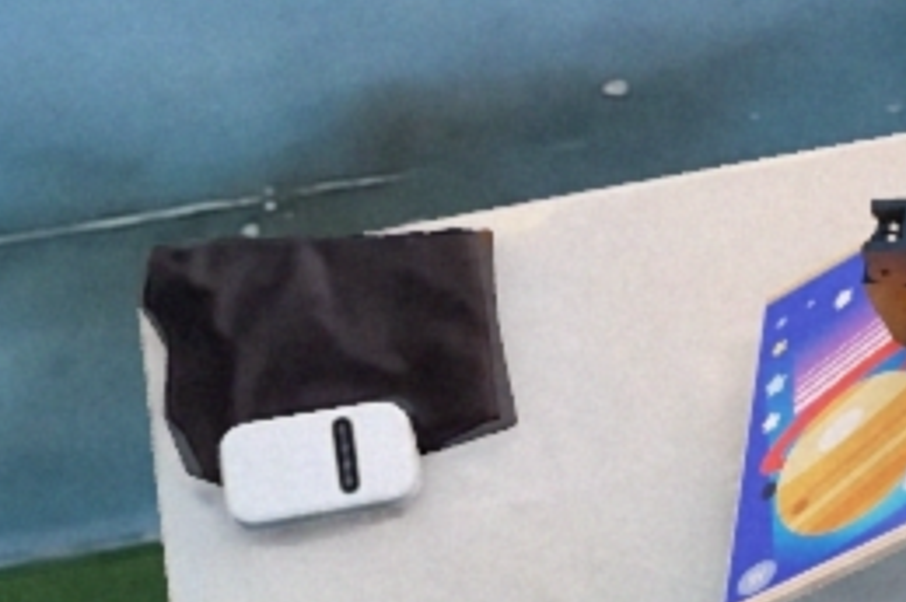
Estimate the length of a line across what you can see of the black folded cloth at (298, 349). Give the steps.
Actual size ≈ 19.5 cm
Opposite edges: (164, 368), (500, 322)
Size in the image = √((500 - 164)² + (368 - 322)²) = 339 px
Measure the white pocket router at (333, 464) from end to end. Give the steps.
Actual size ≈ 10.7 cm
Opposite edges: (224, 483), (416, 451)
Size in the image = √((416 - 224)² + (483 - 451)²) = 195 px
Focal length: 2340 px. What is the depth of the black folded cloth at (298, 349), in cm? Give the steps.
Depth = focal length × actual size / size in the image = 2340 × 19.5 / 339 = 134.6 cm
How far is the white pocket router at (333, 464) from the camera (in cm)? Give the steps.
Depth = focal length × actual size / size in the image = 2340 × 10.7 / 195 = 128.4 cm
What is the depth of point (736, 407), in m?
1.315
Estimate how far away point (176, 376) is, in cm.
134.1
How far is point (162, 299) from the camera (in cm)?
137.3
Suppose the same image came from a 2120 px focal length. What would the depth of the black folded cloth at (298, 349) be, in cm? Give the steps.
Depth = focal length × actual size / size in the image = 2120 × 19.5 / 339 = 121.9 cm
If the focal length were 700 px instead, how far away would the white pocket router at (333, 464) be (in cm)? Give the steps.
Depth = focal length × actual size / size in the image = 700 × 10.7 / 195 = 38.4 cm
